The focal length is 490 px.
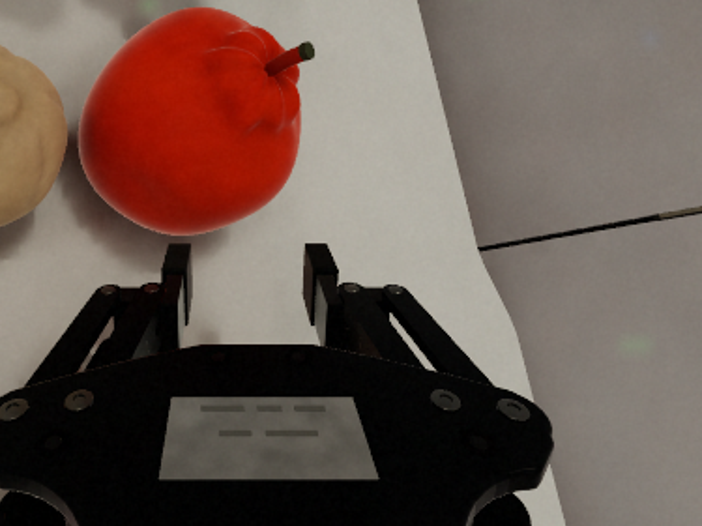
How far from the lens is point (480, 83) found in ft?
1.293

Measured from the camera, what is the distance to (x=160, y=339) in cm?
12.0

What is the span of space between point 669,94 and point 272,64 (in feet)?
0.924

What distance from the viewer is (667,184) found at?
0.332 m

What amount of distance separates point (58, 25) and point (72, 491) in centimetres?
17.3

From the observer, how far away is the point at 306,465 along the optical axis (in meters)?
0.076

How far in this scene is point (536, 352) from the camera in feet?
1.259

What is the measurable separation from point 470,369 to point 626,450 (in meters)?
0.291

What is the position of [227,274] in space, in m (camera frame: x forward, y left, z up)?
(0.206, 0.056, -0.003)

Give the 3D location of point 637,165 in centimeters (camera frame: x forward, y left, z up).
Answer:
(33.9, -16.2, 6.6)

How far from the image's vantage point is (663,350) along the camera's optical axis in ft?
1.119

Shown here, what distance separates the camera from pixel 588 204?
357 millimetres

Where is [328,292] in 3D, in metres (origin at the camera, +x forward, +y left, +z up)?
(0.126, 0.008, -0.006)

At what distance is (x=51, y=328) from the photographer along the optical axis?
5.84 inches

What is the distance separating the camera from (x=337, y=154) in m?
0.277
